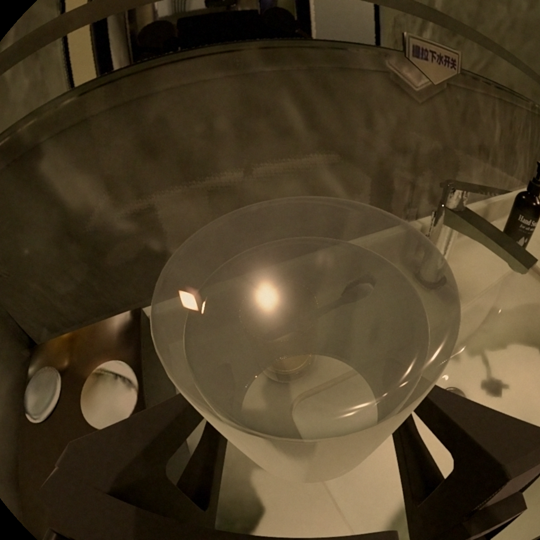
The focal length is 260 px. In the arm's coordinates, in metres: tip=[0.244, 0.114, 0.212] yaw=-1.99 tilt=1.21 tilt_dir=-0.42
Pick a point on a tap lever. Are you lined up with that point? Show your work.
Tap lever: at (475, 188)
Where the gripper would land if it went straight down: (312, 448)
Error right in the picture ≈ 0.187 m
Error up in the picture ≈ 0.179 m
Picture right, in the arm's axes = (cos(yaw), sin(yaw)) = (cos(-1.99), sin(-1.99)) = (-0.407, -0.913)
Picture up, in the arm's axes = (-sin(yaw), cos(yaw)) = (0.913, -0.407)
Move = error right × picture right + error up × picture up = 0.187 × (-0.407, -0.913) + 0.179 × (0.913, -0.407) = (0.087, -0.244) m
New position = tip + move = (0.244, 0.114) + (0.087, -0.244) = (0.331, -0.130) m
Distance to move = √(0.087² + (-0.244)²) = 0.259 m
Lined up (within 0.02 m)? 0.259 ≥ 0.02, so no
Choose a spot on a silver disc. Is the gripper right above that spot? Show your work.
Silver disc: at (104, 392)
Where the gripper would land if it went straight down: (312, 448)
Error right in the picture ≈ -0.179 m
Error up in the picture ≈ 0.003 m
Picture right, in the arm's axes = (cos(yaw), sin(yaw)) = (cos(-1.99), sin(-1.99)) = (-0.407, -0.913)
Picture up, in the arm's axes = (-sin(yaw), cos(yaw)) = (0.913, -0.407)
Move = error right × picture right + error up × picture up = -0.179 × (-0.407, -0.913) + 0.003 × (0.913, -0.407) = (0.076, 0.162) m
New position = tip + move = (0.244, 0.114) + (0.076, 0.162) = (0.320, 0.276) m
Distance to move = √(0.076² + 0.162²) = 0.179 m
Lined up (within 0.02 m)? 0.179 ≥ 0.02, so no
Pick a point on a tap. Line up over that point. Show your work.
Tap: at (455, 201)
Where the gripper would land if it went straight down: (312, 448)
Error right in the picture ≈ 0.180 m
Error up in the picture ≈ 0.198 m
Picture right, in the arm's axes = (cos(yaw), sin(yaw)) = (cos(-1.99), sin(-1.99)) = (-0.407, -0.913)
Picture up, in the arm's axes = (-sin(yaw), cos(yaw)) = (0.913, -0.407)
Move = error right × picture right + error up × picture up = 0.180 × (-0.407, -0.913) + 0.198 × (0.913, -0.407) = (0.108, -0.245) m
New position = tip + move = (0.244, 0.114) + (0.108, -0.245) = (0.352, -0.131) m
Distance to move = √(0.108² + (-0.245)²) = 0.268 m
Lined up before the move (within 0.02 m)? 0.268 ≥ 0.02, so no
